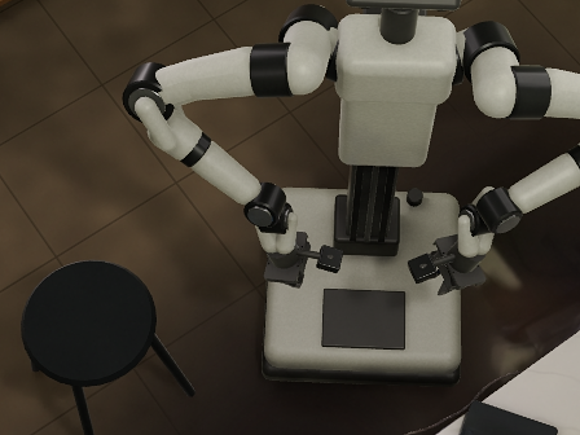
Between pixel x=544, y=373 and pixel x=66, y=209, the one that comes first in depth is pixel x=544, y=373.
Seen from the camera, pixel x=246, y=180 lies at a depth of 2.20 metres.
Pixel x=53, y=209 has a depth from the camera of 3.40 metres.
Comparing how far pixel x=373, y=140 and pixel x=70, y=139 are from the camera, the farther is pixel x=70, y=139.
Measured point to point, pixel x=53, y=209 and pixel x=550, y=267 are 1.33 metres apart.
